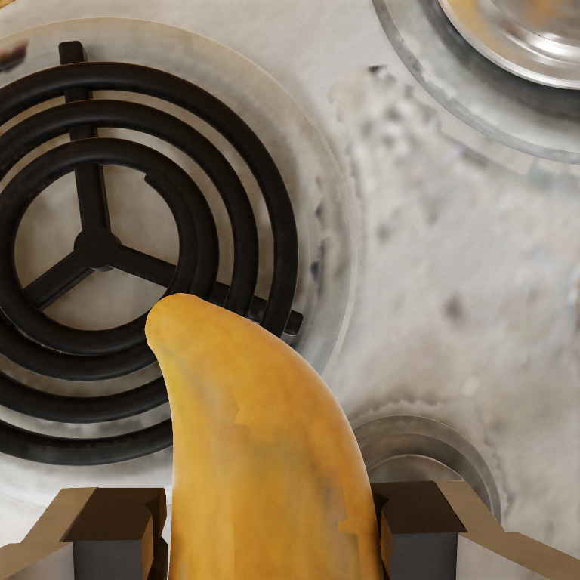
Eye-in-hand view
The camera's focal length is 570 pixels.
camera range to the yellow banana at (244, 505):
6.9 cm
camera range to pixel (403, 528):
7.2 cm
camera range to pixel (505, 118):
15.6 cm
